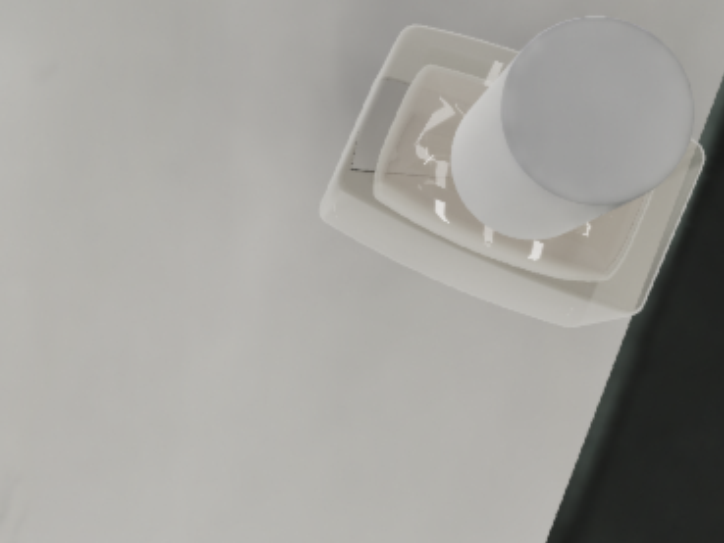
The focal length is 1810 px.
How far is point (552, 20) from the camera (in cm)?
21.3
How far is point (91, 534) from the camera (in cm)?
21.4
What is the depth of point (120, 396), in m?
0.214
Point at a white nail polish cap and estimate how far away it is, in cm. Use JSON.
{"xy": [579, 91], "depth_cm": 14.5}
